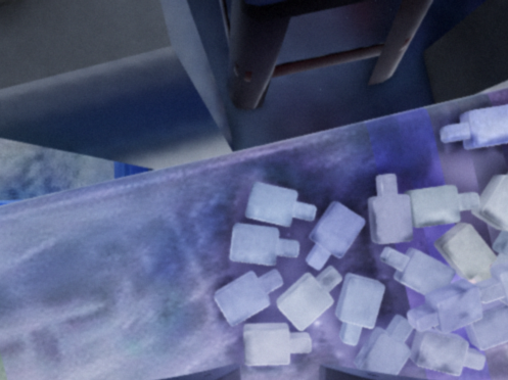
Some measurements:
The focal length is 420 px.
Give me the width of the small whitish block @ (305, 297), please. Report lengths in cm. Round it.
2 centimetres or so.
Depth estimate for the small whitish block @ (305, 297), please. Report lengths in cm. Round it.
The camera is 20 centimetres from the small whitish block @ (305, 297).
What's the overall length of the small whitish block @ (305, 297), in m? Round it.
Estimated 0.03 metres.
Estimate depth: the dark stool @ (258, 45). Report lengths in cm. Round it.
Estimated at 68 centimetres.
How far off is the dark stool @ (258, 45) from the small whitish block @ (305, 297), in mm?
They're about 565 millimetres apart.
